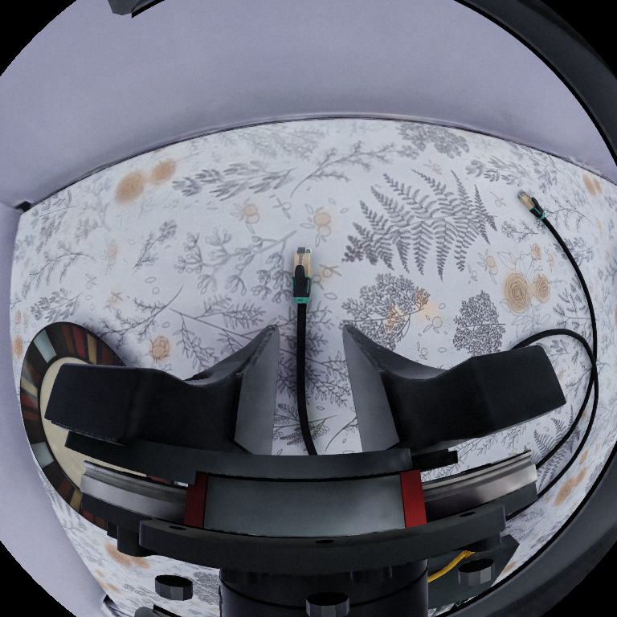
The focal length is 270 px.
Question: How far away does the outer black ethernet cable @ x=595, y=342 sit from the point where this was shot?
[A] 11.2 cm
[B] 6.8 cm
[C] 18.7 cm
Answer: [C] 18.7 cm

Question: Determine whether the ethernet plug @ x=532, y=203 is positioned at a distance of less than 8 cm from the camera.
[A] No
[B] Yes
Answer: [A] No

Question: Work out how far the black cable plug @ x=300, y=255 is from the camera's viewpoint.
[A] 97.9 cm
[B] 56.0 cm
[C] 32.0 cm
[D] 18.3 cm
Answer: [D] 18.3 cm

